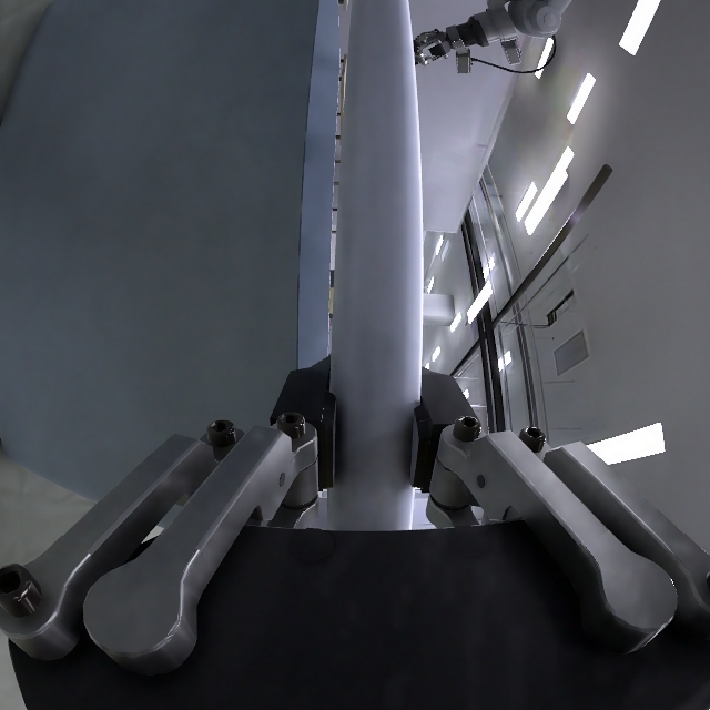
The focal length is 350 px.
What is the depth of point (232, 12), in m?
0.152
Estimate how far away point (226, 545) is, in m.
0.037
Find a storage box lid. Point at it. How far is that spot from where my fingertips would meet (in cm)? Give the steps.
Where the fingertips would meet: at (367, 361), depth ≈ 13.3 cm
Storage box lid: at (383, 98), depth ≈ 8.3 cm
Forward = object depth - fingertip depth = 8.3 - 13.3 = -5.0 cm
Right of the fingertips ≈ 0.3 cm
Down from the fingertips ≈ -7.6 cm
Distance = √(forward² + right² + down²) = √((-5.0)² + 0.3² + (-7.6)²) = 9.1 cm
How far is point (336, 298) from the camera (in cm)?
8.4
